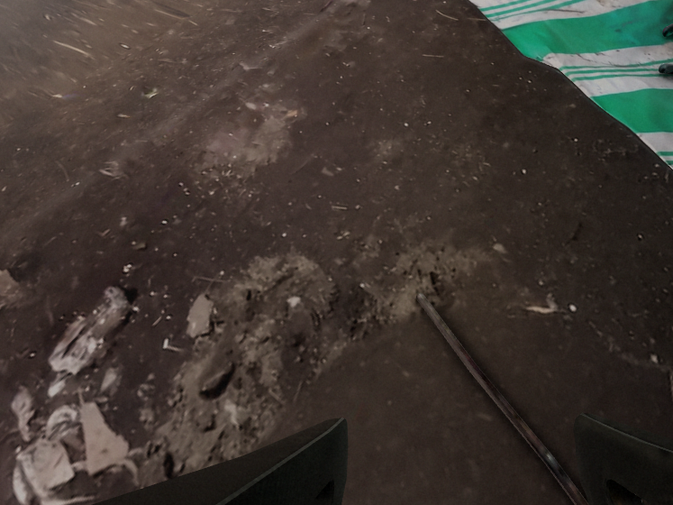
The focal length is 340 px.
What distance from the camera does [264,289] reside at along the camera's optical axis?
1.141 ft

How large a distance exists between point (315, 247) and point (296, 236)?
0.084 ft

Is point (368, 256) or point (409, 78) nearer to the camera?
point (368, 256)

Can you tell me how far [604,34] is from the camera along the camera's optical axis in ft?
1.318

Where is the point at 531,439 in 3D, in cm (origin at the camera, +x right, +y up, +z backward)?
(14.3, -13.5, -21.5)

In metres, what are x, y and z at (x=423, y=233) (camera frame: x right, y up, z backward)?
(0.096, 0.019, -0.330)

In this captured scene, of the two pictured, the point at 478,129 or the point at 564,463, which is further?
the point at 478,129

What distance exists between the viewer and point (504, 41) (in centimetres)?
42.0

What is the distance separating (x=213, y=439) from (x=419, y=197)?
27.8 centimetres

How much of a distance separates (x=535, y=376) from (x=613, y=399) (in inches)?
2.29

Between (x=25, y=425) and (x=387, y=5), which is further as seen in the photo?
(x=387, y=5)

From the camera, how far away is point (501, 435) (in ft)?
0.752

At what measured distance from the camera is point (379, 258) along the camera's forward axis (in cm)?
33.4

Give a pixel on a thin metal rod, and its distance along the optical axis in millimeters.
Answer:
[577, 497], 191 millimeters

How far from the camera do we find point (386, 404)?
0.887ft

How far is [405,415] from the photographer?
26.1cm

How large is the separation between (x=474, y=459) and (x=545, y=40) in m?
0.515

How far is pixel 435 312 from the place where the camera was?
0.921 feet
